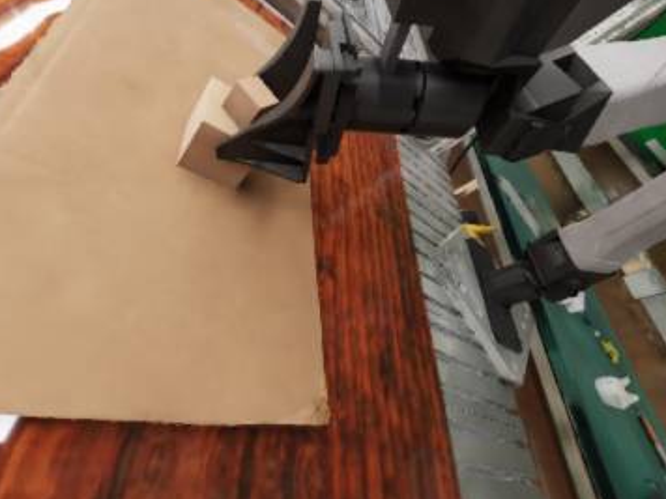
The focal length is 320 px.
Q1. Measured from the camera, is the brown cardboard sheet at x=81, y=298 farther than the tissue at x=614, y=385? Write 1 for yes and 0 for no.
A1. 0

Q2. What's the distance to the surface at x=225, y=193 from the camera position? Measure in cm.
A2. Approximately 29.3 centimetres.

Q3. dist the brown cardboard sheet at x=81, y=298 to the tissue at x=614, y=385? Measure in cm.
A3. Approximately 105.6 centimetres.

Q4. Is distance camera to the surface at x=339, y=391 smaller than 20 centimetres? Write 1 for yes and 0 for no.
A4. 0

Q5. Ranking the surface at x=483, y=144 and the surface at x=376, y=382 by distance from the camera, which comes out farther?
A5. The surface at x=376, y=382.

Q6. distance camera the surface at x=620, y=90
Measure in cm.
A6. Approximately 25.7 centimetres.

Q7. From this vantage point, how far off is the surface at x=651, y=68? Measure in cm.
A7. Approximately 25.9 centimetres.

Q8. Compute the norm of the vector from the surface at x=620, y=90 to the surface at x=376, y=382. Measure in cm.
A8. Approximately 30.4 centimetres.

